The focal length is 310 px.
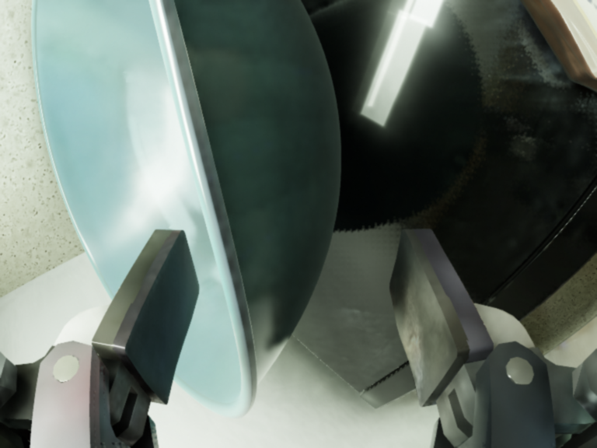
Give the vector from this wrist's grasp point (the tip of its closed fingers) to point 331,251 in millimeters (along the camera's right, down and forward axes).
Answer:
(24, 12, 136)

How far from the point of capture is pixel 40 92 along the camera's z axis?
18.5 cm

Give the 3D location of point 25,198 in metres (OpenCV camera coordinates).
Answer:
(-0.284, -0.026, 0.233)

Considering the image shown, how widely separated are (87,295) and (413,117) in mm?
373

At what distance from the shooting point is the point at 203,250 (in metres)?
0.256

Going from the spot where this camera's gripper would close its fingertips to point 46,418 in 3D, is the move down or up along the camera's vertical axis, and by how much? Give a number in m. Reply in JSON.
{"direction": "down", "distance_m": 0.019}

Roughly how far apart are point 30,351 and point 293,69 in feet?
1.237

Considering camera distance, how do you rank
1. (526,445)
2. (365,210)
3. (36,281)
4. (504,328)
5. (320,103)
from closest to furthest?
(526,445) → (504,328) → (320,103) → (365,210) → (36,281)

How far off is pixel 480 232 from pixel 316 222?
106mm

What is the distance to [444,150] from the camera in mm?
136

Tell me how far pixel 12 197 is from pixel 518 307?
424 mm

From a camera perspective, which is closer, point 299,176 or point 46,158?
point 299,176

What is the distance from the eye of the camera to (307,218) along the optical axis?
0.243 ft

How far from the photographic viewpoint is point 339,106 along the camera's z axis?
0.164m

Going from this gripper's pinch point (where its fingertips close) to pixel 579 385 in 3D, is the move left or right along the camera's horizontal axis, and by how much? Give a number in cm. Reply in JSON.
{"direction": "right", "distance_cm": 4.6}

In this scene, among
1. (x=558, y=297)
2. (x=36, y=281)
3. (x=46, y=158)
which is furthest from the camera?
(x=558, y=297)

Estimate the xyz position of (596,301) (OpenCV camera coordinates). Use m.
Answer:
(0.437, 0.113, 0.293)

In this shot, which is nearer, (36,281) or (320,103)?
(320,103)

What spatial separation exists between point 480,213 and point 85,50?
30.8 centimetres

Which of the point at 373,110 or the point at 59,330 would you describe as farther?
the point at 59,330

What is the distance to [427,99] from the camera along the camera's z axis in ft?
0.428

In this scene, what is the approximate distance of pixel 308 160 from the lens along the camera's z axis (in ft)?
0.231

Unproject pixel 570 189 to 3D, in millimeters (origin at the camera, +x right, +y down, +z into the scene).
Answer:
(121, -15, 100)

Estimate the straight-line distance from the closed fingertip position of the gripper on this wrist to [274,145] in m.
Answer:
0.033

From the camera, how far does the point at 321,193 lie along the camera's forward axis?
0.081 metres

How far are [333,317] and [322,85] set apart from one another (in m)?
0.206

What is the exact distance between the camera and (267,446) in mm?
244
